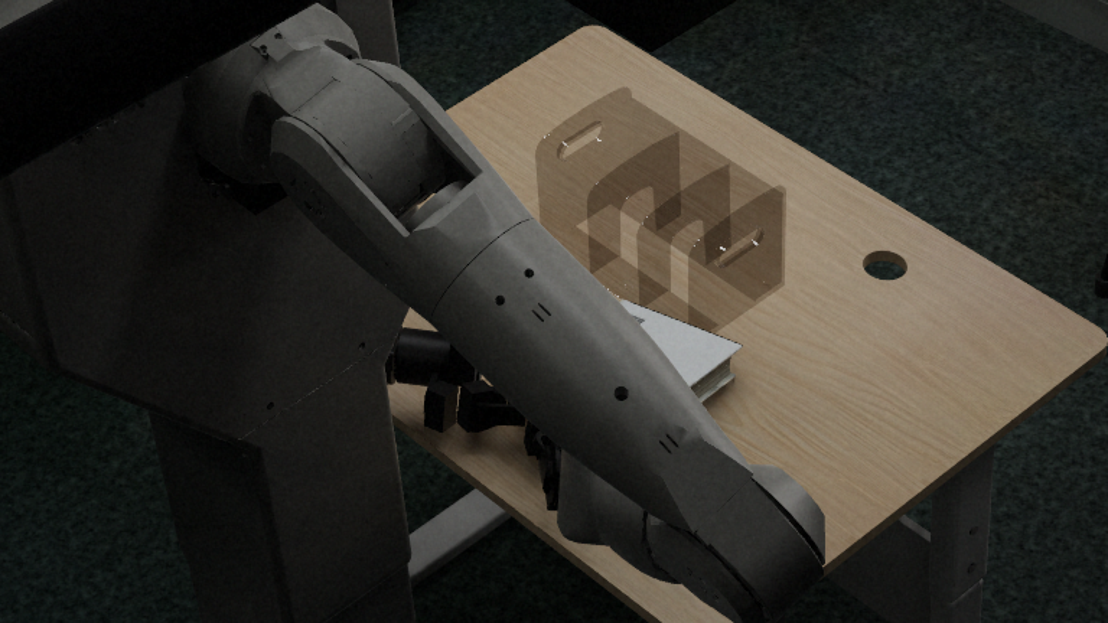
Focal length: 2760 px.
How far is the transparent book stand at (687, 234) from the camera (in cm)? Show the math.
Physical size ≈ 29.8 cm
Edge pixels: (541, 140), (776, 291)
Apparent size = √((776 - 541)² + (291 - 140)²) = 279 px
Depth = focal length × physical size / apparent size = 2760 × 29.8 / 279 = 294.8 cm
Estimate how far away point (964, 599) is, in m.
2.977
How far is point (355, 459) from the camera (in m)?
2.546
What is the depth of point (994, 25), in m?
4.302
